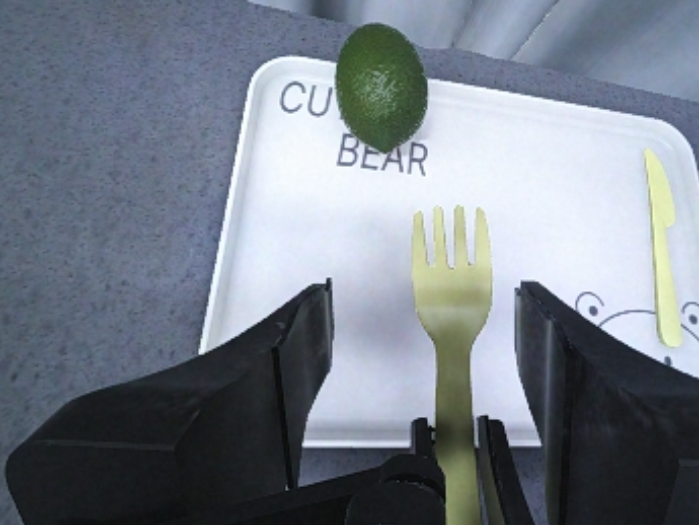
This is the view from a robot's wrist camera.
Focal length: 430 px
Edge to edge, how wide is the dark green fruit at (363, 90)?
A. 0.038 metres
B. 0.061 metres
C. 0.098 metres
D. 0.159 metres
B

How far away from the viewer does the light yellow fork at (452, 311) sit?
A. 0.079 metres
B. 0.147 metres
B

